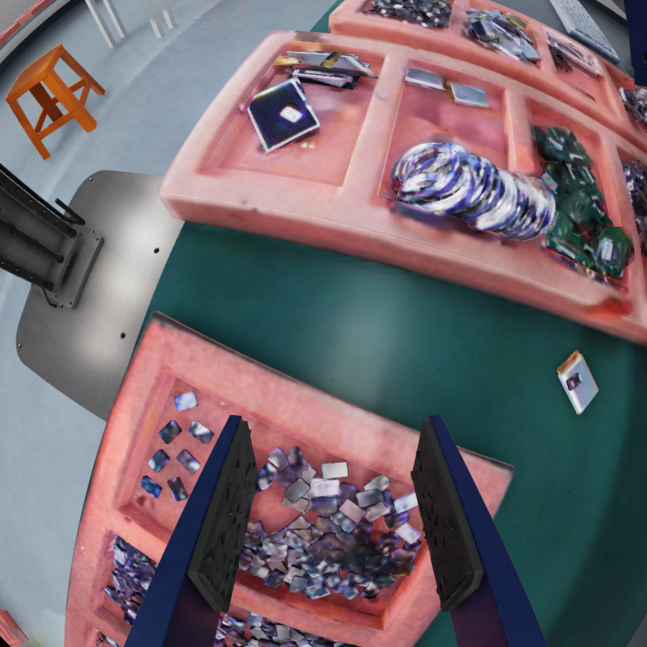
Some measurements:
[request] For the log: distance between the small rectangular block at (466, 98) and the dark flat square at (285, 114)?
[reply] 155 millimetres
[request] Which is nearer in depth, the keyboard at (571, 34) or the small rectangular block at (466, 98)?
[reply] The small rectangular block
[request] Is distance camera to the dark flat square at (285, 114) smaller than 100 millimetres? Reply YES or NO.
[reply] NO
